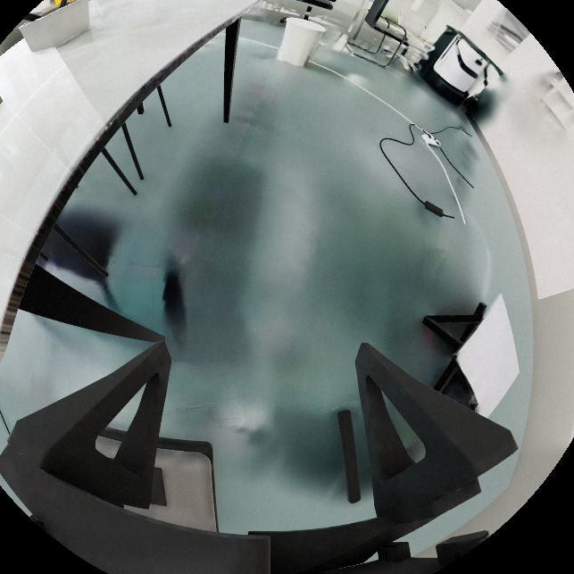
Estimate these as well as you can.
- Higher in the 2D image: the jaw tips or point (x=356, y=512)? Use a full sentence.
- In the 2D image, the jaw tips appear higher than point (x=356, y=512).
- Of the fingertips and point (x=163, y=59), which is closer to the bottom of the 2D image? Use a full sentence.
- The fingertips are nearer the bottom of the 2D image than point (x=163, y=59).
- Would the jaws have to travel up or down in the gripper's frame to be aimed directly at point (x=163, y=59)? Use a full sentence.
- To aim directly at point (x=163, y=59), the end effector must shift, in its own frame, up.
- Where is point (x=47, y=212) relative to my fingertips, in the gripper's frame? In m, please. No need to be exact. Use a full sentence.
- The hand-frame displacement from the fingertips to point (x=47, y=212) is 0.14 meters left, 0.06 meters up and 0.04 meters forward.
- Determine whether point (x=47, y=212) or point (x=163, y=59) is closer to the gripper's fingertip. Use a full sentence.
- Of point (x=47, y=212) and point (x=163, y=59), the one closer to the gripper's fingertips is point (x=47, y=212).
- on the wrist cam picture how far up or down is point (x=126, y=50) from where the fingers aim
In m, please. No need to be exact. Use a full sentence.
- In the wrist view, the vertical jog that puts the tool tip in line with point (x=126, y=50) is 0.23 meters up.
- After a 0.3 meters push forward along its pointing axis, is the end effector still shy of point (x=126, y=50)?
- No.
